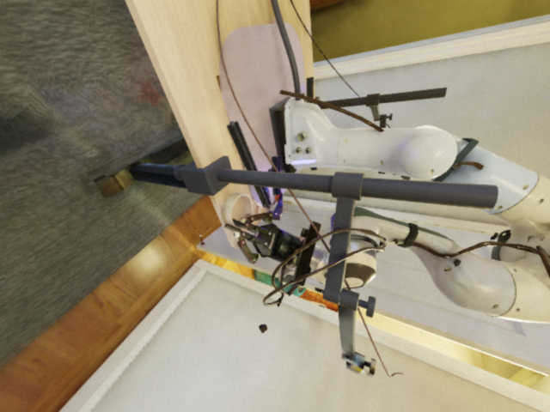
What is the distance between the camera and pixel [301, 309] (m)? Reply in plain English. Answer: Pixel [301, 309] sits about 1.134 m away.
Where along the depth axis is pixel [479, 377], counting from the camera (m)? Reply in plain English. Answer: About 0.842 m.
camera distance: pixel [339, 223] less than pixel [212, 20]? True or false? Answer: True
How do pixel [15, 318] and pixel [429, 73] compare, which is closer to the camera? Reply in plain English. Answer: It's pixel [15, 318].
Tell me how far into the scene pixel [187, 332] sits, measured from the camera. Report lengths in m. Reply in plain English. Answer: It's roughly 1.134 m from the lens.
